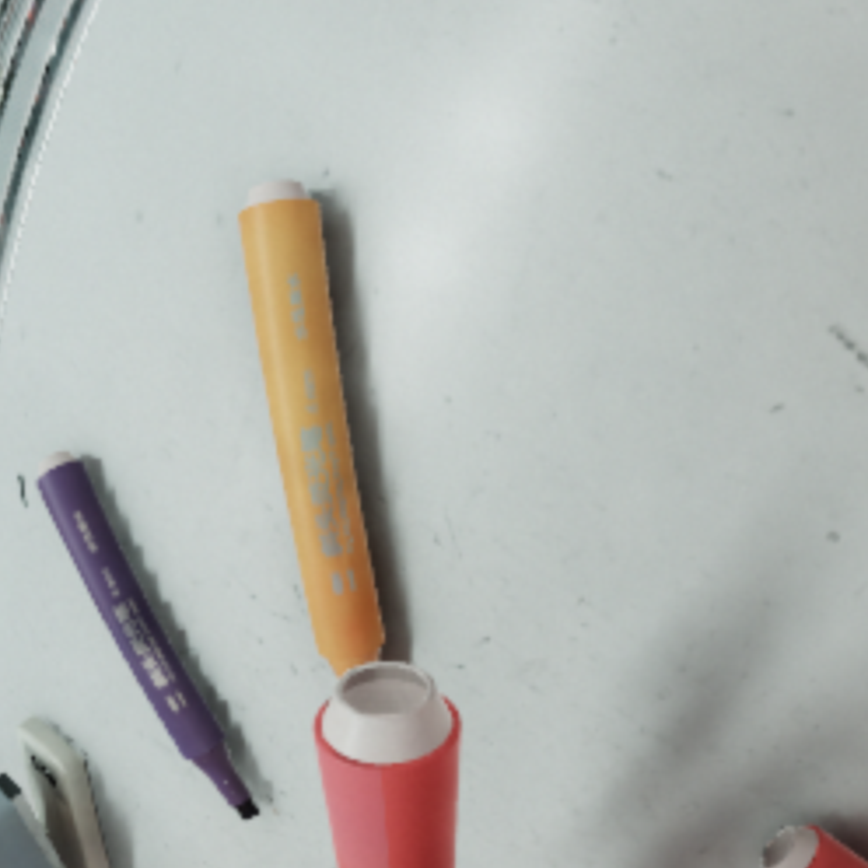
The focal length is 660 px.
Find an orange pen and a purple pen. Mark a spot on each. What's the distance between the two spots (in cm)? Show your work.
Orange pen: pixel (288, 225), depth: about 11.5 cm
Purple pen: pixel (68, 516), depth: about 16.5 cm
Offset across the image: about 9.8 cm
Depth offset = 16.5 - 11.5 = 5.0 cm
Distance = sqrt(offset across the image^2 + depth offset^2) = sqrt(9.8^2 + 5.0^2) = 11.0 cm
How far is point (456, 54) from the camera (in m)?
0.108
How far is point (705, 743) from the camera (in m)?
0.119
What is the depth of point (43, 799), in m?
0.237
